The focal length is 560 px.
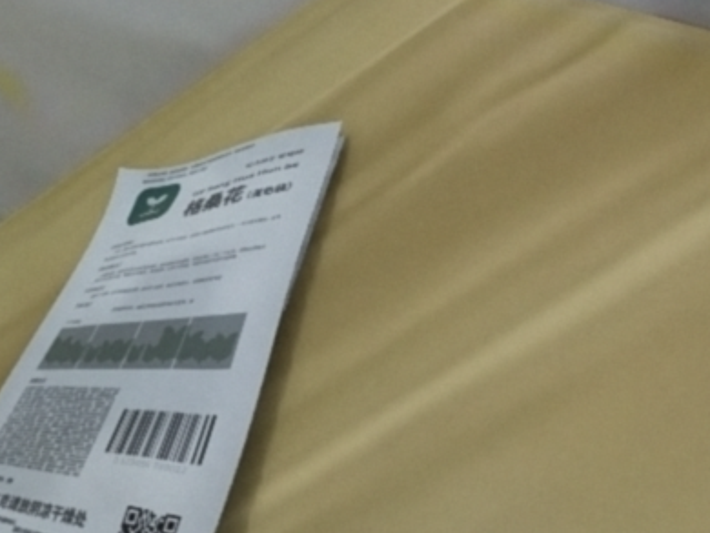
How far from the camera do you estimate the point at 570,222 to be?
5.76 inches

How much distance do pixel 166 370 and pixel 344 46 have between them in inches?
6.93

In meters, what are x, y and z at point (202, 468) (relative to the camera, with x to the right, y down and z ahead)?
(-0.038, 0.048, 0.137)

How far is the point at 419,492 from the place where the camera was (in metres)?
0.120

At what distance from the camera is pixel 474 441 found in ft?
0.402

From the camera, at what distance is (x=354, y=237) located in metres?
0.174

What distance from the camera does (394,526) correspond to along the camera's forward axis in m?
0.118

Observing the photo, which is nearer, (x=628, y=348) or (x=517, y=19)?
(x=628, y=348)

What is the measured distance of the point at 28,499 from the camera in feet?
0.498

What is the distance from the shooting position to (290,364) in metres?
0.153

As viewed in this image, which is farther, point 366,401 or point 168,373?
point 168,373

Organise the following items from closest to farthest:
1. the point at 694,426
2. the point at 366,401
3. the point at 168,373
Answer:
the point at 694,426, the point at 366,401, the point at 168,373

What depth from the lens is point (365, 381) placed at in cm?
14.1

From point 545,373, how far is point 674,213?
0.047 m

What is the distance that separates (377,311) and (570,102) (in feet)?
0.277

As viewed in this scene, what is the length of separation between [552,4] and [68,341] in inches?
8.41

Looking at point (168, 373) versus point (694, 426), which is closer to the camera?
point (694, 426)

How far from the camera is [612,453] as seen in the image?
112 millimetres

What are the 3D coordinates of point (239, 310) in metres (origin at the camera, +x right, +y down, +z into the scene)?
(-0.035, 0.012, 0.165)

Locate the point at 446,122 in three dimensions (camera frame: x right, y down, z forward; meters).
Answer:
(0.029, -0.049, 0.191)

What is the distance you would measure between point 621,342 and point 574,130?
6.7 cm

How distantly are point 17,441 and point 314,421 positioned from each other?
0.335 ft

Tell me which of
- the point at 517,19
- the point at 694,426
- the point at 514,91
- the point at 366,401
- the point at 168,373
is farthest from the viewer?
the point at 517,19
